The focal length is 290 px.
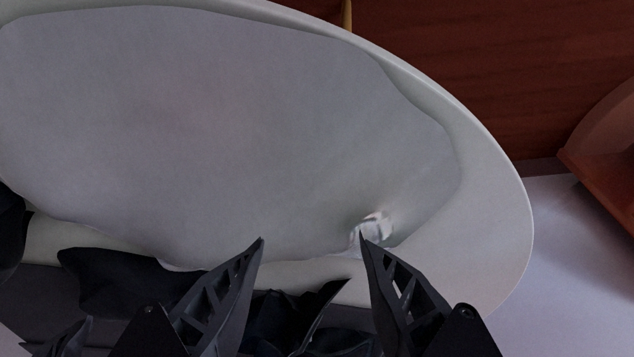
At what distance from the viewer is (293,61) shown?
0.174 metres

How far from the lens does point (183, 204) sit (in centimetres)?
24.7

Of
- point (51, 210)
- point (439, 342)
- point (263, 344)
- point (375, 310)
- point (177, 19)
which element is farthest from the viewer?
point (263, 344)

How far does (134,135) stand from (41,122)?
5.4 cm

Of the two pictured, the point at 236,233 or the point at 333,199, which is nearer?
the point at 333,199

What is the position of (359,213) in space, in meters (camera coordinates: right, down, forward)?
(0.037, 0.031, 0.258)

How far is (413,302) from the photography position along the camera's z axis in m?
0.130

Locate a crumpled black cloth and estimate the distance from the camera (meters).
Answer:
[286,333], 0.396 meters

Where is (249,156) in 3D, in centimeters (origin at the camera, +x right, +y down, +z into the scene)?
(-5.0, -1.6, 21.7)

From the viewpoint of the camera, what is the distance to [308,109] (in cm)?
19.4

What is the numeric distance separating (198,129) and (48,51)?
0.088 m

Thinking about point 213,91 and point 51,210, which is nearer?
point 213,91

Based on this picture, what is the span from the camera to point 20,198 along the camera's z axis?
25.8cm

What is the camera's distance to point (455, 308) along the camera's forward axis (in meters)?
0.099

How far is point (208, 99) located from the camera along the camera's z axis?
187 millimetres

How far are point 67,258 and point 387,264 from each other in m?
0.373

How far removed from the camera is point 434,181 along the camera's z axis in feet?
0.813

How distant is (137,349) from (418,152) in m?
0.203
